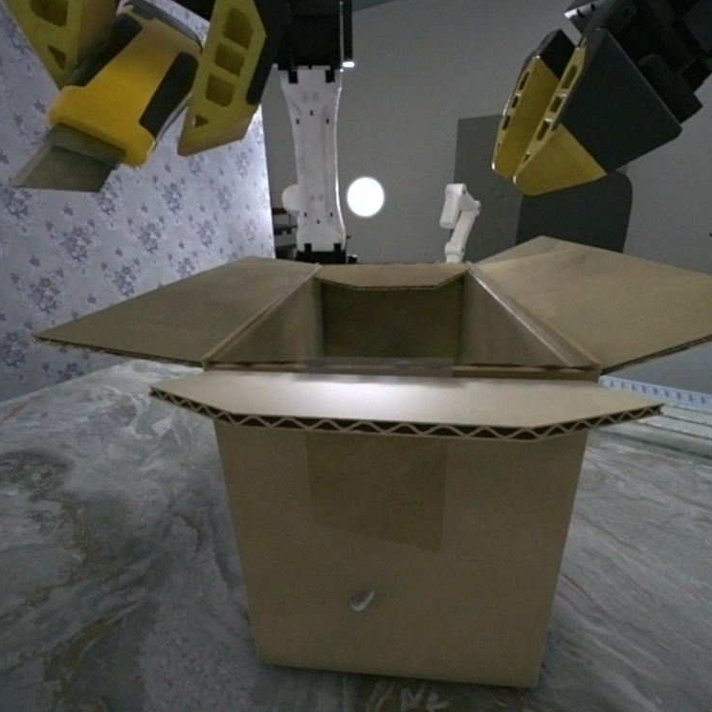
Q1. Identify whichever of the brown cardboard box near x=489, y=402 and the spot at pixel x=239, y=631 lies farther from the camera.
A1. spot at pixel x=239, y=631

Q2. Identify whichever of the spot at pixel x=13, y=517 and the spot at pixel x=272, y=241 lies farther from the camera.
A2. spot at pixel x=272, y=241

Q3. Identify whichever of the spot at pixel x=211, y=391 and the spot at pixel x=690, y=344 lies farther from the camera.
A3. spot at pixel x=690, y=344

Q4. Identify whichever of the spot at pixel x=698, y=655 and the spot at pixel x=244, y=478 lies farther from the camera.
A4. spot at pixel x=698, y=655

